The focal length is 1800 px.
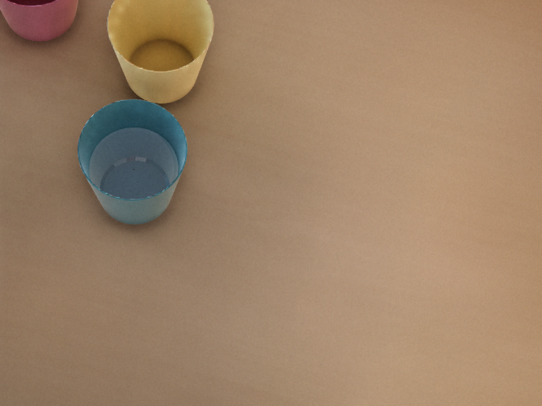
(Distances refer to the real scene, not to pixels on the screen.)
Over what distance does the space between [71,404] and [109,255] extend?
11.4cm

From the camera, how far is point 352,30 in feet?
4.517

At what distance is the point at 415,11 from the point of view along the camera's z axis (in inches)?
54.53

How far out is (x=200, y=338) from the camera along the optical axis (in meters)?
1.287

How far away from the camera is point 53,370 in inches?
50.13

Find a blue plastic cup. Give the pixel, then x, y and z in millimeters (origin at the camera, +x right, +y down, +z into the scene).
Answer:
(125,156), at (-103, -33, 1283)

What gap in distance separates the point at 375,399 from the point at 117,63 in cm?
32.1

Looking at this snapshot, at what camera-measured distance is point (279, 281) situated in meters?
1.304

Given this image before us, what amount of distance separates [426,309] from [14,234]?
0.304m

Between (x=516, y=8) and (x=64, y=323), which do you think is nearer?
(x=64, y=323)

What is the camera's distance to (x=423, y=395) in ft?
4.201

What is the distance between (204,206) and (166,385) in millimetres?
138

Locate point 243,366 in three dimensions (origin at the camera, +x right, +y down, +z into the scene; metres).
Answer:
(-0.020, 0.116, 1.281)

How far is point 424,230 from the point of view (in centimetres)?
132.4

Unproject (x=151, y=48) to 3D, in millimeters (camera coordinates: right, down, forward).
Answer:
(-90, -117, 1361)

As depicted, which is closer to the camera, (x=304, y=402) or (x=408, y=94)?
(x=304, y=402)

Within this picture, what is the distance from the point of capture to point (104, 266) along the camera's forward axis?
130.2 cm
